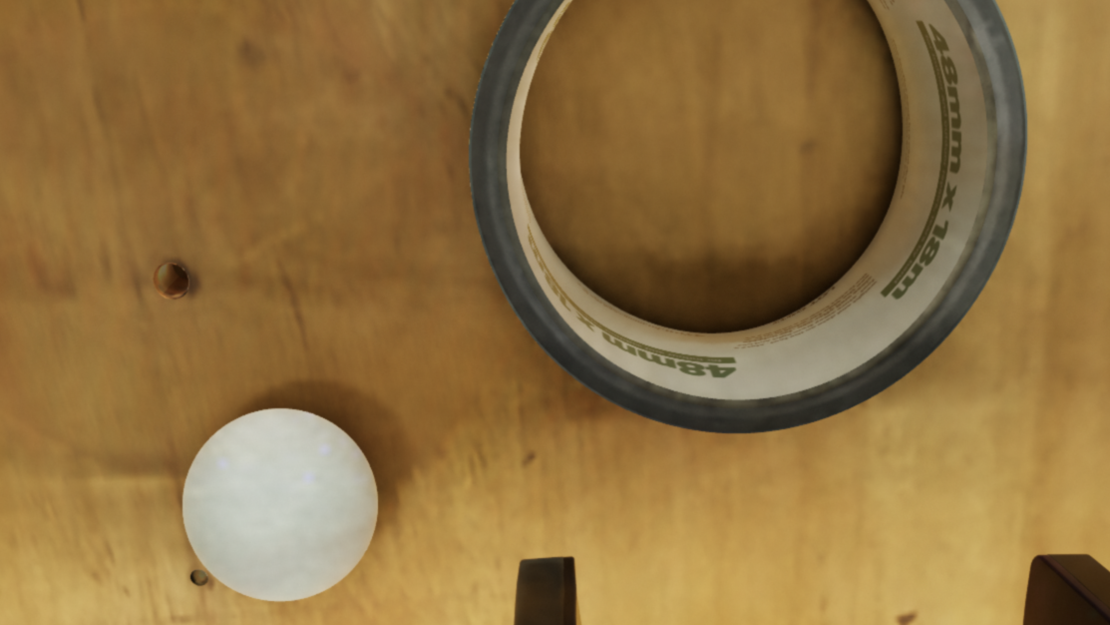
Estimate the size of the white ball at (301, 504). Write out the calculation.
Physical size ≈ 3.9 cm
Edge pixels: (182, 504), (377, 504)
Size in pixels = 377 - 182 = 195 px
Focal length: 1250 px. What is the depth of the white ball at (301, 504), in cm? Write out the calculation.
Distance = focal length * physical size / size in pixels = 1250 * 3.9 / 195 = 25.0 cm
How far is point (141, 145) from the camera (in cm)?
25.4
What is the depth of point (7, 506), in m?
0.284
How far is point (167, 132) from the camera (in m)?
0.253
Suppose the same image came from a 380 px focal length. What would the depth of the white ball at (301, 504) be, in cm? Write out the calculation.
Distance = focal length * physical size / size in pixels = 380 * 3.9 / 195 = 7.6 cm
